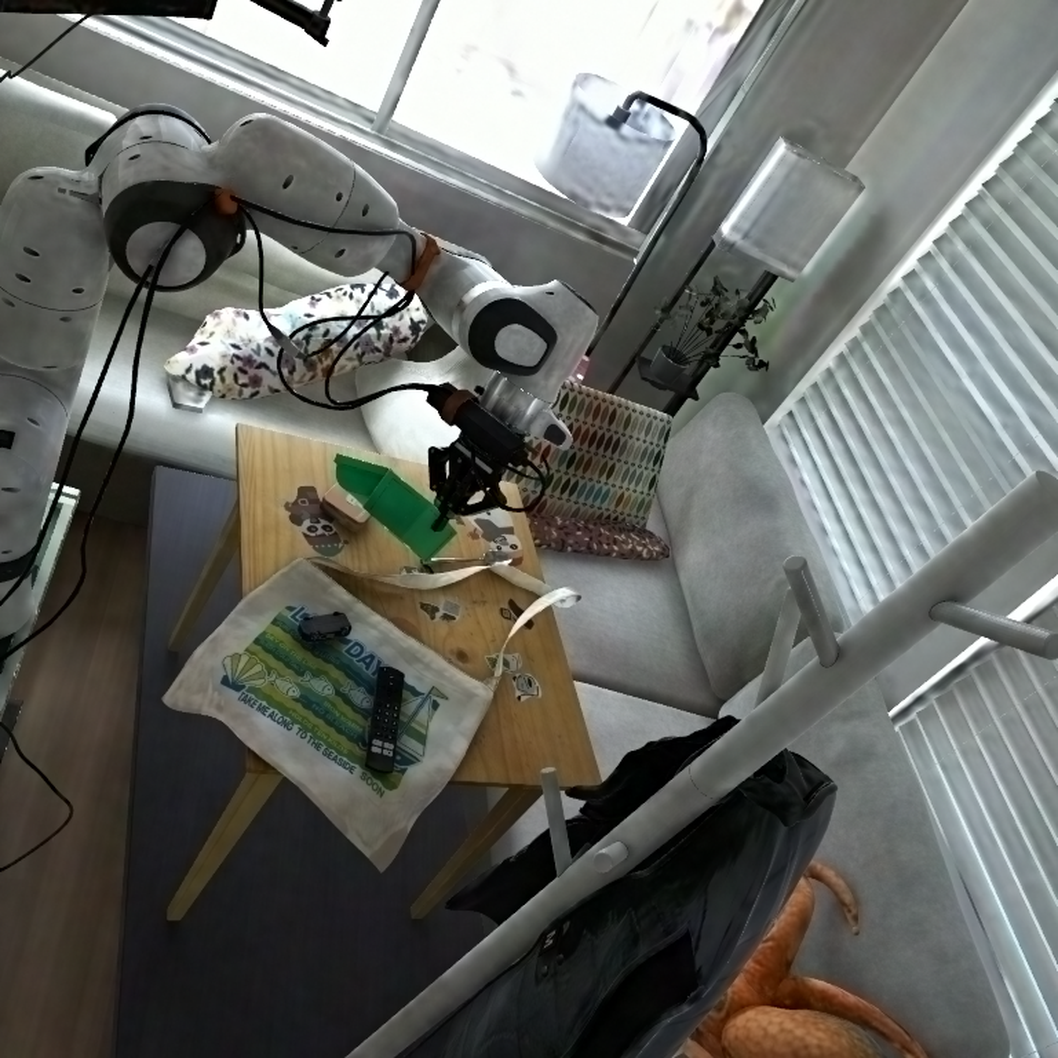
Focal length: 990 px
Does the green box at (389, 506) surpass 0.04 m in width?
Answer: yes
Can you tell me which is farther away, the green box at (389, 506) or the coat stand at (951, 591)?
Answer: the green box
